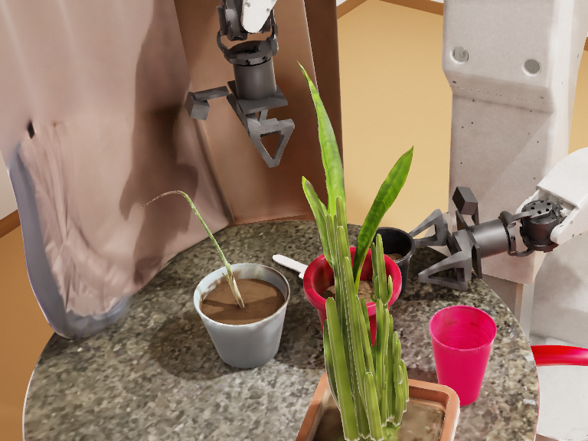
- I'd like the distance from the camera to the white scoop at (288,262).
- about 1.65 m
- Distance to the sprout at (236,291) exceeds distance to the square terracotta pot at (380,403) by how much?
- about 0.31 m
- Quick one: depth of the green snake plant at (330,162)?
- about 1.37 m
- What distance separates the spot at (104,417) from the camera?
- about 1.40 m
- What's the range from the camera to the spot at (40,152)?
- about 1.26 m
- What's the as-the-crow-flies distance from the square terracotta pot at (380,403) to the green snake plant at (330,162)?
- about 0.39 m
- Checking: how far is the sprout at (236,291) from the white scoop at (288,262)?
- about 0.24 m
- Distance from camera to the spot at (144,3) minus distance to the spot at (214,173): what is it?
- about -0.27 m
